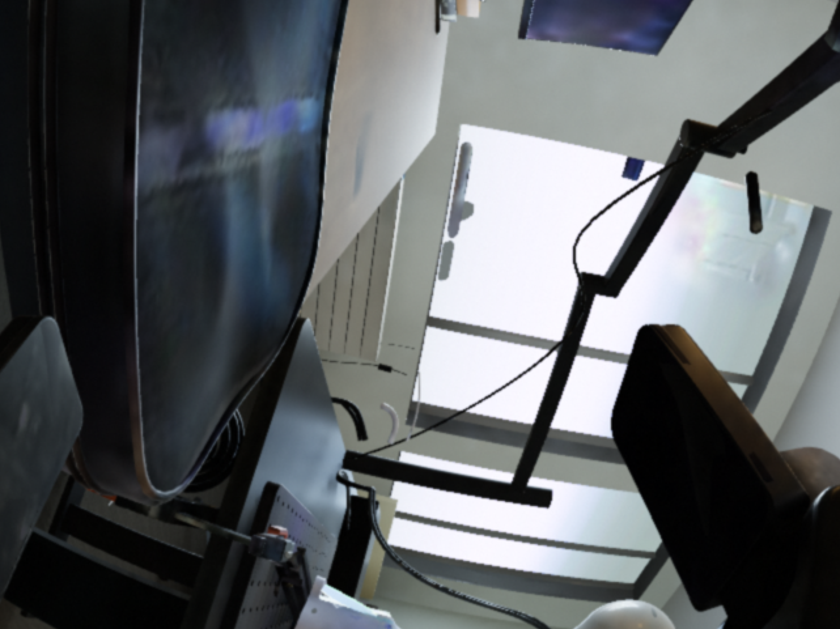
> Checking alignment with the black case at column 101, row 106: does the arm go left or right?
Left.
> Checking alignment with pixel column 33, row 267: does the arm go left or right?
Left.
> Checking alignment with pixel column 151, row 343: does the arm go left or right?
Left.
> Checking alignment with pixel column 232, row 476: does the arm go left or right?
Left.
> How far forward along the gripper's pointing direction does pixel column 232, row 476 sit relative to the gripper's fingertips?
Around 20.6 centimeters.
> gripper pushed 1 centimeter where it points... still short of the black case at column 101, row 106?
Yep.
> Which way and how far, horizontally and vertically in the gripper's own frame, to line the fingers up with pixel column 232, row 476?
Left 8.2 centimeters and down 27.2 centimeters.
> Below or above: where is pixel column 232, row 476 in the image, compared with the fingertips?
Below.
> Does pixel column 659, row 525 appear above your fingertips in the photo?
Nope.
